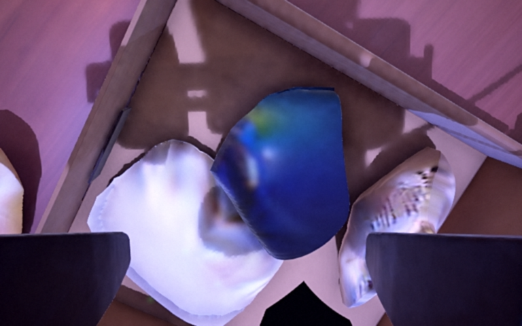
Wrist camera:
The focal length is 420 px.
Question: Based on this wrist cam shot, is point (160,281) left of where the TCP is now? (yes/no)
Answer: yes

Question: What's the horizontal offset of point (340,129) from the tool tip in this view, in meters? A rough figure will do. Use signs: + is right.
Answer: 0.04

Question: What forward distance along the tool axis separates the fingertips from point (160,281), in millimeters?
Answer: 74

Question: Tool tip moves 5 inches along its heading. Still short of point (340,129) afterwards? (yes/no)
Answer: no

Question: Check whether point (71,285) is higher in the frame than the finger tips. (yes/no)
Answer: no

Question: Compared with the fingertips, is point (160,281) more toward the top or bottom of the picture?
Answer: bottom

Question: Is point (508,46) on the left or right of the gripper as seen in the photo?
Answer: right

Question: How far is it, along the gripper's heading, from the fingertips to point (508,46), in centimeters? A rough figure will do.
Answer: 12

